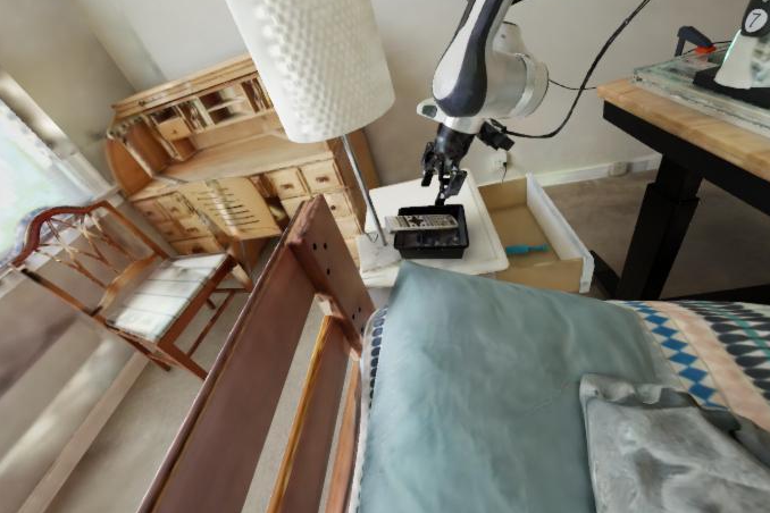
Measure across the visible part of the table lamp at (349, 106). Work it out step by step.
Actual size ≈ 20.3 cm
Edge pixels: (287, 135), (392, 87)
Size in pixels = √((392 - 287)² + (135 - 87)²) = 115 px
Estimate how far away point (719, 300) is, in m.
0.98
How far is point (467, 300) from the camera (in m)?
0.55
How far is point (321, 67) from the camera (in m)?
0.44
